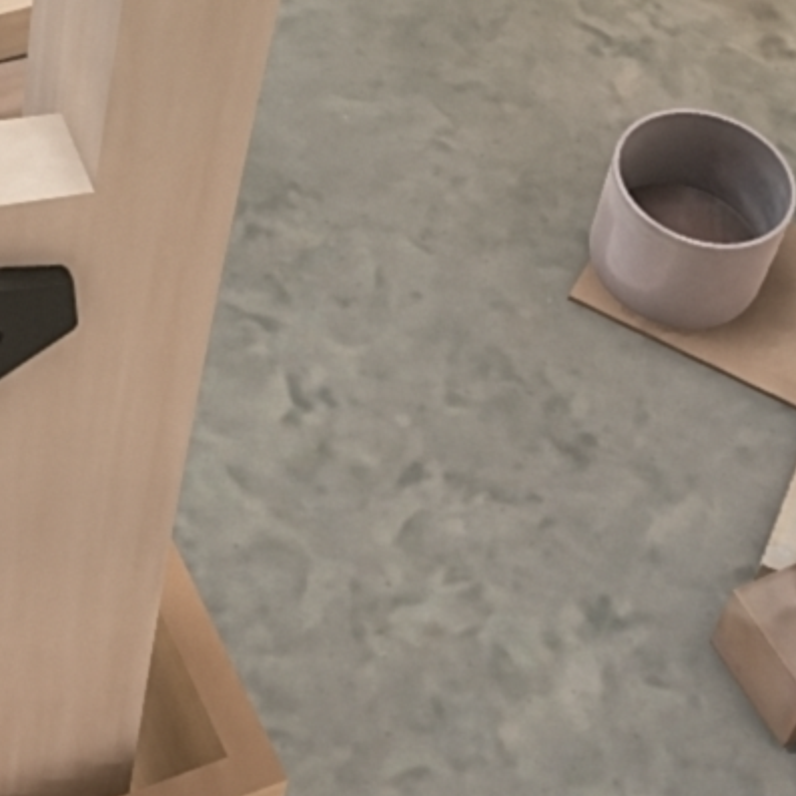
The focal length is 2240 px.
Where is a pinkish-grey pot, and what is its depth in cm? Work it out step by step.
Pixel: (678, 219)
Edges: (657, 322), (725, 116)
Size in pixels = sqrt((725 - 657)**2 + (322 - 116)**2) = 217 px
Actual size ~ 9.6 cm
Distance = focal length * actual size / size in pixels = 2240 * 9.6 / 217 = 99.1 cm
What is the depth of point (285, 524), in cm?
86.1
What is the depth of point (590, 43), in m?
1.081
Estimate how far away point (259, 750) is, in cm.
54.7
